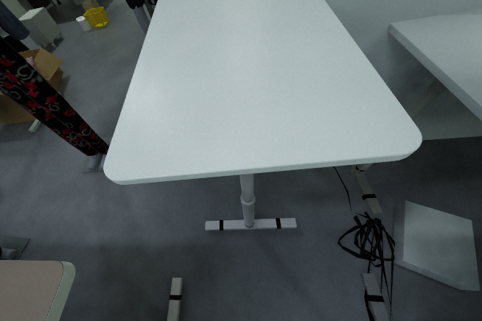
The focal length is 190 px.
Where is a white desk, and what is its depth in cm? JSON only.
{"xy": [256, 54], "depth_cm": 51.3}
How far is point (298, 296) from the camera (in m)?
0.929
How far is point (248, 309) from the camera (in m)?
0.934
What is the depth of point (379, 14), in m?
0.670
